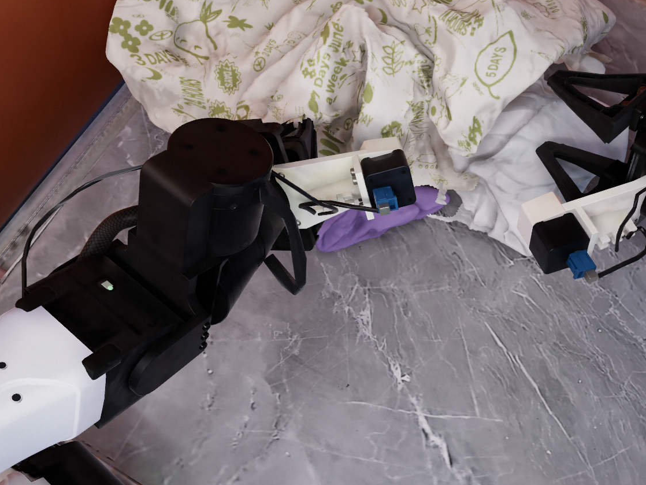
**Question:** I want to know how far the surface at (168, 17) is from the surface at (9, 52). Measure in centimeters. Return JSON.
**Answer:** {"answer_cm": 15.6}

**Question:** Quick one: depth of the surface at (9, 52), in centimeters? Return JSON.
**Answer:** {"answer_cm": 70.5}

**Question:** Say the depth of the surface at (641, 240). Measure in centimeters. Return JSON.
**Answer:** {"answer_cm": 70.4}

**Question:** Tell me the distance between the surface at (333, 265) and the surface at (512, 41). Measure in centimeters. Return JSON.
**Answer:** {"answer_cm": 27.0}

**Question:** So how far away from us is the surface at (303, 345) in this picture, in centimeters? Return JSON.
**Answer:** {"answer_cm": 68.9}

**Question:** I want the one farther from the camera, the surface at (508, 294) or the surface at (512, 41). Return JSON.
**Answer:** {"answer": "surface at (508, 294)"}

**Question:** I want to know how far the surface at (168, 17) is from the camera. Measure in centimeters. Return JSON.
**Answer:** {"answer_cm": 73.3}

